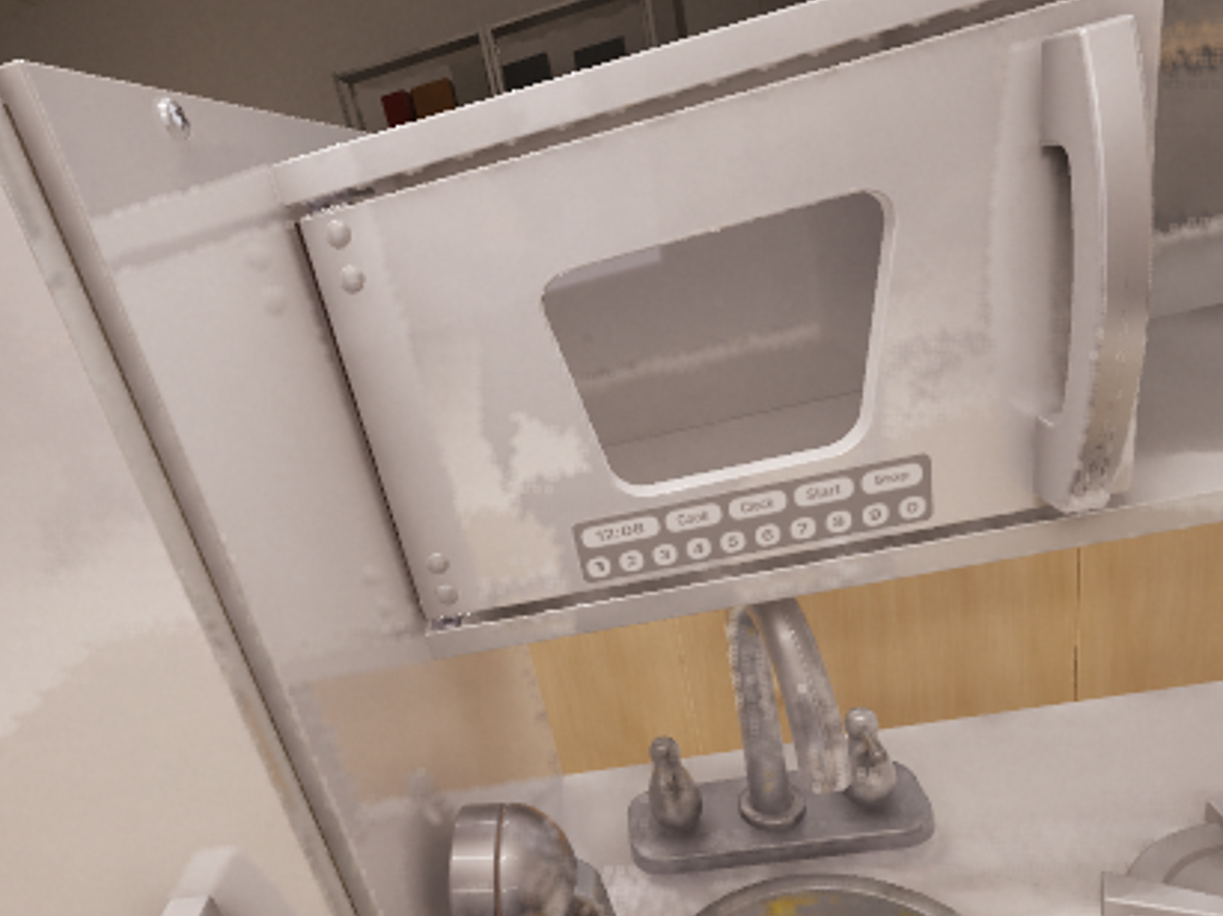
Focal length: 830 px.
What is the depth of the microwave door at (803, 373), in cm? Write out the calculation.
Actual span ≈ 12.9 cm
Edge pixels: (725, 98), (851, 540)
Apparent span = √((851 - 725)² + (540 - 98)²) = 460 px
Depth = focal length · actual span / apparent span = 830 · 12.9 / 460 = 23.3 cm
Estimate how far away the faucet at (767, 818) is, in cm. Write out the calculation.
Actual span ≈ 15.2 cm
Edge pixels: (628, 835), (928, 800)
Apparent span = √((928 - 628)² + (835 - 800)²) = 302 px
Depth = focal length · actual span / apparent span = 830 · 15.2 / 302 = 41.8 cm
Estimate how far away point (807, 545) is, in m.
0.256
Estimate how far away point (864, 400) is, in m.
0.242
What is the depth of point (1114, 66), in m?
0.181
